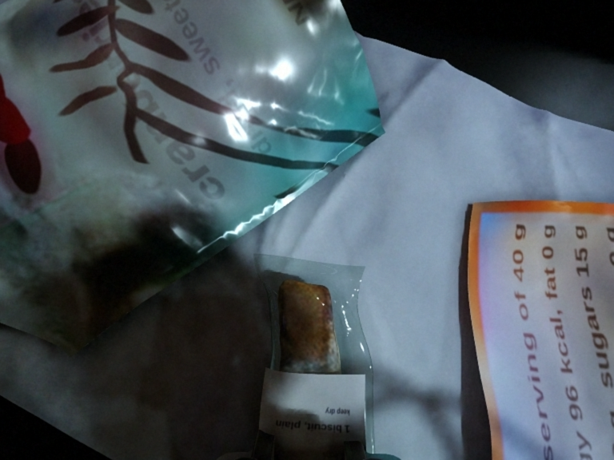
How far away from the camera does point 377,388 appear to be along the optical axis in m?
0.159

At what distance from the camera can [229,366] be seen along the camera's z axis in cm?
16.2

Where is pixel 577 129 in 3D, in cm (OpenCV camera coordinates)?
(13.5, -5.0, 17.7)

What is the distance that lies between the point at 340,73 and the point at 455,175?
77 millimetres

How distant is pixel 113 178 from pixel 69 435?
11.2 centimetres

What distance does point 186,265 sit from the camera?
6.17 inches

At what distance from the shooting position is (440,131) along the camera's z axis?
182 millimetres

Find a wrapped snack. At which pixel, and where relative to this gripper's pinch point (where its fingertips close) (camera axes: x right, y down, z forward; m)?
[333, 370], offset (0.009, -0.034, -0.019)

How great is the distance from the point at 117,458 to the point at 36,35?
18.3 cm

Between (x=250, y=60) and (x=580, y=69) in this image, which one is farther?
(x=580, y=69)

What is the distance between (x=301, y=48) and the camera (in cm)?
14.8

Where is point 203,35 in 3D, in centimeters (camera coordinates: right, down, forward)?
(-4.1, -7.8, 14.2)

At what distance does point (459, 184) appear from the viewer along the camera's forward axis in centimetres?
17.9

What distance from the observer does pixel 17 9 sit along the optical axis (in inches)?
6.07

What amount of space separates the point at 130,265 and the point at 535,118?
0.206 meters

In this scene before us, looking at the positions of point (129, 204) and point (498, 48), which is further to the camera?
point (498, 48)

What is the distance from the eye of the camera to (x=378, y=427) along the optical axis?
15.5 cm
